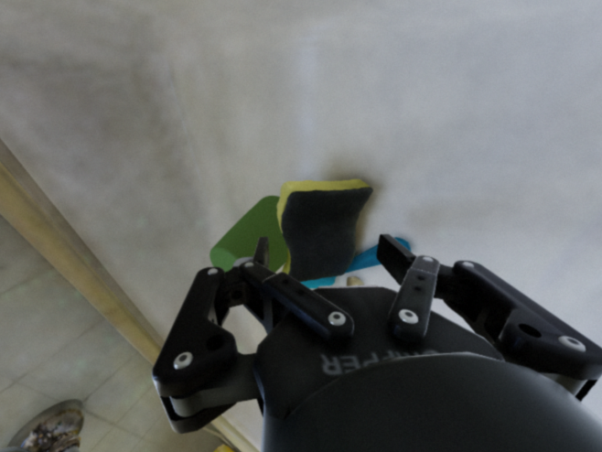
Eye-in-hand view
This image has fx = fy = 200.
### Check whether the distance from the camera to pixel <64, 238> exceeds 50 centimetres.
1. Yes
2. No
2

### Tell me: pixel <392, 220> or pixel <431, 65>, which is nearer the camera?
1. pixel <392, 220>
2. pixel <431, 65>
2

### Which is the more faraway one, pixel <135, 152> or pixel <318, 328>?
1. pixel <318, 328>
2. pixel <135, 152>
2

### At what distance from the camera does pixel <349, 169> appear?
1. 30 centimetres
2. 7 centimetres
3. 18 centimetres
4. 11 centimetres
3

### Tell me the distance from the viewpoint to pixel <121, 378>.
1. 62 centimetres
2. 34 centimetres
2

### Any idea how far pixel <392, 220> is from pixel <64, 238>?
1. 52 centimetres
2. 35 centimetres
2

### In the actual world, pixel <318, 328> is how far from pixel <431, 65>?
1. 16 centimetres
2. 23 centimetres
1

